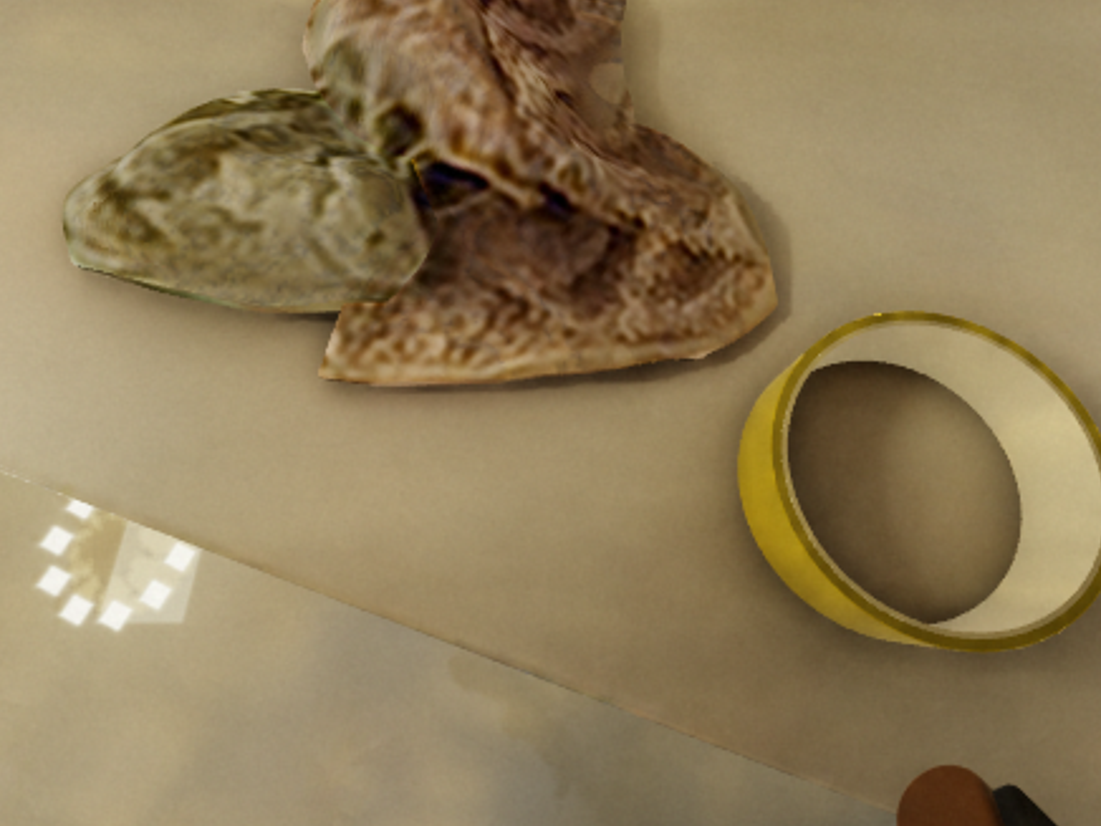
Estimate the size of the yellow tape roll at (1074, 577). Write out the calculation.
Real span ~ 8.3 cm
Edge pixels: (815, 609), (1052, 372)
Span in the image = sqrt((1052 - 815)**2 + (609 - 372)**2) = 335 px
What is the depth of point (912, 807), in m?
0.09
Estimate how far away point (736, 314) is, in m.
0.17
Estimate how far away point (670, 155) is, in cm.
17.9
